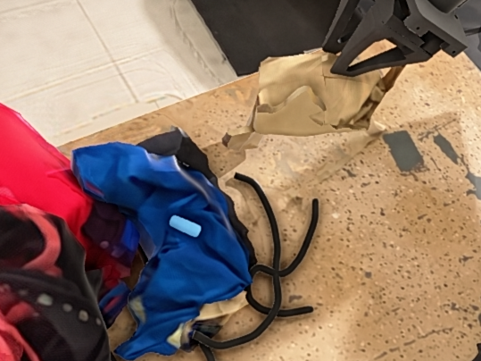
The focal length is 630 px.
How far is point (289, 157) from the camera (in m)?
0.613
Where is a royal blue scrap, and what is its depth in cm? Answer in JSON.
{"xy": [176, 294], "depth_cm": 50.6}
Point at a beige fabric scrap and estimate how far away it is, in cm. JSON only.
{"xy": [282, 97], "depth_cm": 52.6}
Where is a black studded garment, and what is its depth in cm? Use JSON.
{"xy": [13, 257], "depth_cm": 41.3}
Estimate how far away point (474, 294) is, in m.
0.578
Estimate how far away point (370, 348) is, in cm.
53.6
